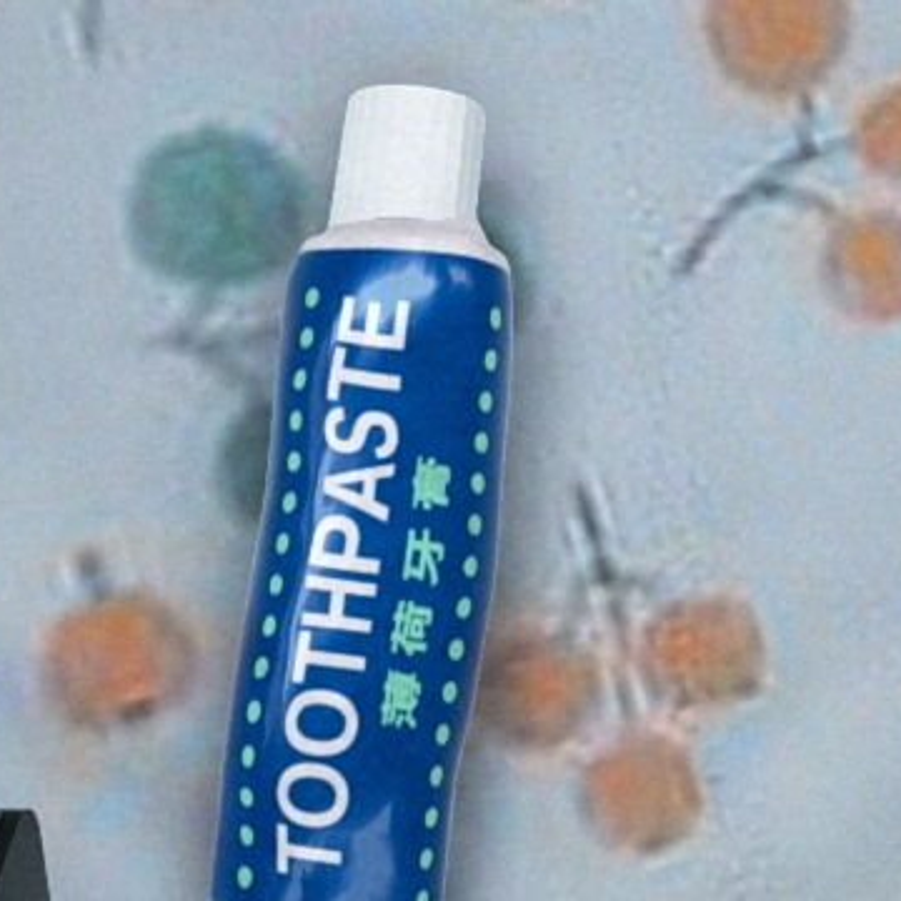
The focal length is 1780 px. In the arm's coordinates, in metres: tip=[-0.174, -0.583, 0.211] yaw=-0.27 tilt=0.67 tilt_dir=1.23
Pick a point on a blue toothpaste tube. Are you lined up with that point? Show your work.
Blue toothpaste tube: at (396, 654)
Where the gripper would land if lowered straight down: (487, 824)
Offset right in the image ≈ -0.015 m
Offset up in the image ≈ 0.026 m
Image right, in the arm's axes = (cos(yaw), sin(yaw)) = (cos(-0.27), sin(-0.27)) = (0.964, -0.267)
Image up, in the arm's axes = (-sin(yaw), cos(yaw)) = (0.267, 0.964)
Move = offset right × image right + offset up × image up = -0.015 × (0.964, -0.267) + 0.026 × (0.267, 0.964) = (-0.008, 0.029) m
New position = tip + move = (-0.174, -0.583) + (-0.008, 0.029) = (-0.182, -0.554) m
Distance to move = √((-0.008)² + 0.029²) = 0.030 m
Lined up (within 0.02 m)? 0.030 ≥ 0.02, so no
